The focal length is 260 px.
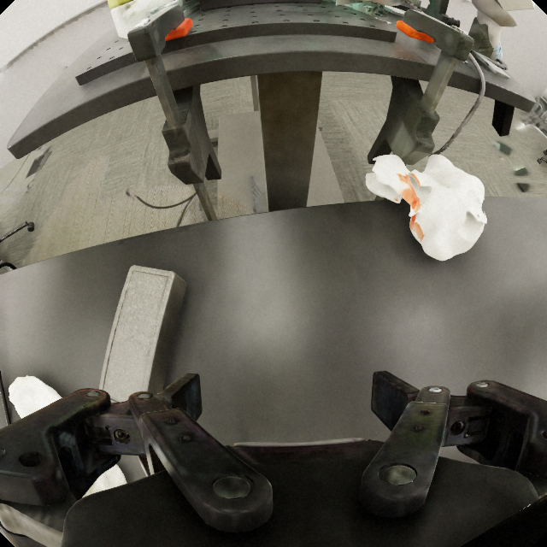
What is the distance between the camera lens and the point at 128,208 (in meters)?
1.161

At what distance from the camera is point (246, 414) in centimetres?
19.3

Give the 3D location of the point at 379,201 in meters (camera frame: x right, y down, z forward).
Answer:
(0.117, -0.080, 0.262)

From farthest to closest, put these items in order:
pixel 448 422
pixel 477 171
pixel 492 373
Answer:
pixel 477 171 → pixel 492 373 → pixel 448 422

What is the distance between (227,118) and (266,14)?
3.228ft

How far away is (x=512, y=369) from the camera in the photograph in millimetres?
186

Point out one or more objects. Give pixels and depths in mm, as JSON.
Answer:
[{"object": "grey block", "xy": [147, 369], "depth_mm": 177}]

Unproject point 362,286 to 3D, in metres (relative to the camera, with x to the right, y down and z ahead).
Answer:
(0.082, 0.012, 0.229)

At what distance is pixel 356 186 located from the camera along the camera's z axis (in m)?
1.142

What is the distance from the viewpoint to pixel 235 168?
884 millimetres

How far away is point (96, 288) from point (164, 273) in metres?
0.108

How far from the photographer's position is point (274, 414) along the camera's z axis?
0.192 metres

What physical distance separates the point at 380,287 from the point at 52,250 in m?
1.630

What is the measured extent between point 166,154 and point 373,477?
5.182 ft

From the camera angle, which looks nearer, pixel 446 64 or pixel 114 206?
pixel 446 64

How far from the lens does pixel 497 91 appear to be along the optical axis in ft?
0.483

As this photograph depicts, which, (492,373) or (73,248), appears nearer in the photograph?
(492,373)

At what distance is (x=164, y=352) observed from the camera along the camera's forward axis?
0.198m
